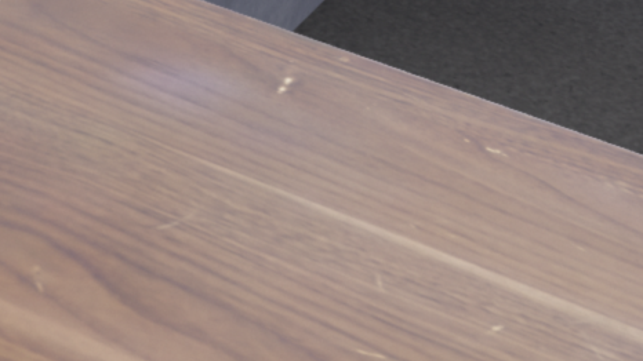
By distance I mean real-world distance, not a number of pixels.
distance between the spot at 512,252 and the spot at 101,276: 14.4 cm
estimated depth of the spot at 55,179: 52.3 cm
the spot at 4,288 distance from lens: 47.3 cm
dist the spot at 145,28 to the spot at 3,128: 9.7 cm
more remote of the spot at 145,28 and the spot at 512,252: the spot at 145,28
the spot at 101,276 observed depth: 48.6 cm
depth of the spot at 211,250: 50.7 cm
the spot at 3,128 depth (from camera): 54.3 cm
